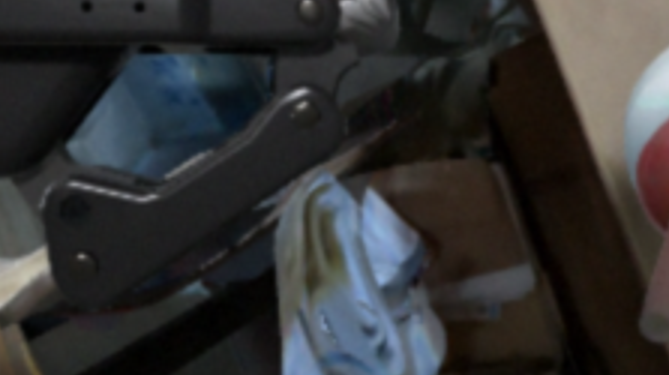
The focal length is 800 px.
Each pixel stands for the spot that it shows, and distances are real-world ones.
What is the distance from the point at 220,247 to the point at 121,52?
0.702 metres

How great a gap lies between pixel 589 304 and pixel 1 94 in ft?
2.598

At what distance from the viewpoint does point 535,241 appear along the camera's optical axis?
88.0 centimetres

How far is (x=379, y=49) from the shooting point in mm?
152

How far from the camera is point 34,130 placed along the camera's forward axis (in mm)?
142

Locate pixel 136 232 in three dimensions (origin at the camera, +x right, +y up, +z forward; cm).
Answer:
(-3.5, -0.8, 14.2)

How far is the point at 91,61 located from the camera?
0.142 metres

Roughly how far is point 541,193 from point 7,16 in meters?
0.795

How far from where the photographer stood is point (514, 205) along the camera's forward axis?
89.5 cm

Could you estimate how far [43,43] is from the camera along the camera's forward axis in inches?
5.40

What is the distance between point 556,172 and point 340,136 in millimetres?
759

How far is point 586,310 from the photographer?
85.2cm

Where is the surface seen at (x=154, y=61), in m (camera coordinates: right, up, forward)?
(-0.255, 0.179, 1.112)

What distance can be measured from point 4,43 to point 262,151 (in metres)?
0.049

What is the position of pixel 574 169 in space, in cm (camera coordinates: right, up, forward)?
(25.5, 2.1, 85.4)

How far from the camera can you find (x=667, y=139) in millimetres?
154

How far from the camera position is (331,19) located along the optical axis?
144 mm
